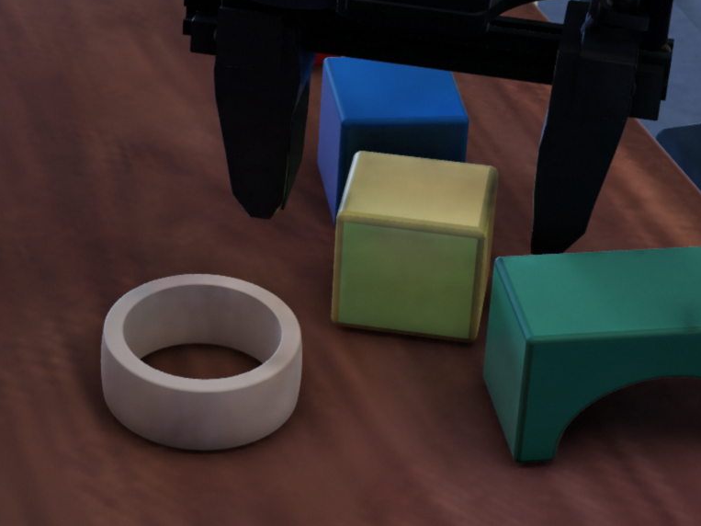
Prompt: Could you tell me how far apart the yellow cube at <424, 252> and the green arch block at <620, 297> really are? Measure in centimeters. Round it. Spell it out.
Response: Five centimetres.

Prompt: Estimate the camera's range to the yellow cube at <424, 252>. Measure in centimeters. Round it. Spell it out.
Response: Fifty-five centimetres.

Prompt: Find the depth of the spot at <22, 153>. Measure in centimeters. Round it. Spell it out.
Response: Sixty-one centimetres.

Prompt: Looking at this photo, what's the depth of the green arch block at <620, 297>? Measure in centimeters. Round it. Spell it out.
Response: Fifty-two centimetres.

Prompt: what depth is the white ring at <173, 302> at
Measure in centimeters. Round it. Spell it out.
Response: Fifty-four centimetres.

